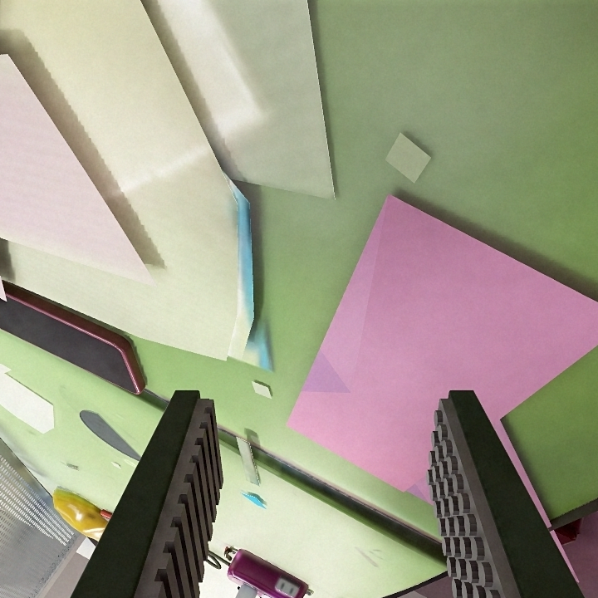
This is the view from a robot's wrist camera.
Question: Please find the distance between the small paper square seen at (405, 163) and the gripper's fingertips. Answer in m.
Answer: about 0.098 m

Question: Please find the distance between the black phone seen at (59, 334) and the gripper's fingertips. Answer in m.
Answer: about 0.338 m

Question: Please find the distance between the point at (96, 102) and the gripper's fingertips. Answer in m.
Answer: about 0.161 m

Question: Please find the distance between the point at (127, 144) and the gripper's fingertips. Answer in m.
Answer: about 0.155 m

Question: Please find the distance between the point at (48, 164) and the gripper's fingertips. Answer in m.
Answer: about 0.185 m

